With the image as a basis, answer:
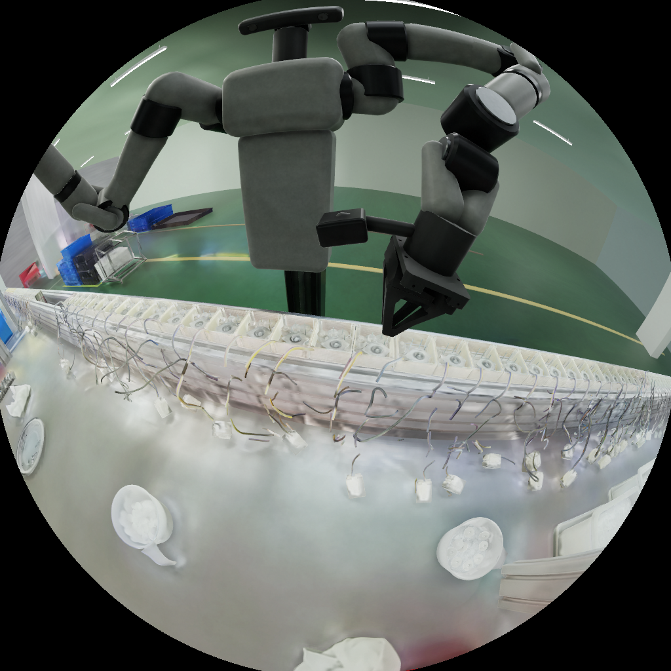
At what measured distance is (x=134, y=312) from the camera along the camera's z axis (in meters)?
0.324

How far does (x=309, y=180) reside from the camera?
1.092 feet

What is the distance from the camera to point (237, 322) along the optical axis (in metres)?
0.309

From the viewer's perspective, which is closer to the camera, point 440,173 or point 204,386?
point 440,173

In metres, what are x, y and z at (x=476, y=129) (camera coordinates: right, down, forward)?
(0.122, -0.178, 0.123)

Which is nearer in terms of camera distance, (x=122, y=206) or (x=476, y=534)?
(x=476, y=534)

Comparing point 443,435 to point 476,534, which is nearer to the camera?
point 476,534

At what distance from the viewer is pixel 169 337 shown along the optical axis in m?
0.311

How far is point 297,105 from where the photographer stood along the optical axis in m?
0.222

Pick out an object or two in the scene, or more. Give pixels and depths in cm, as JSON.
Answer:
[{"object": "cream housing", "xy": [197, 319], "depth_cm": 31.0}]

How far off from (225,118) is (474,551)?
0.742 metres

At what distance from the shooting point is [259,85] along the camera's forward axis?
195mm

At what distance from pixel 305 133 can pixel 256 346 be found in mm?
337

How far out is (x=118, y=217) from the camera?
0.952 feet

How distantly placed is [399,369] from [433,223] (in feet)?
0.564

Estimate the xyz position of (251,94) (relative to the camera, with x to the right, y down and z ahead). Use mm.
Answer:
(-126, -362, 205)

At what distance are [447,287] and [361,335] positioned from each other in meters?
0.146

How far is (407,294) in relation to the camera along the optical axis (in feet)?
0.672
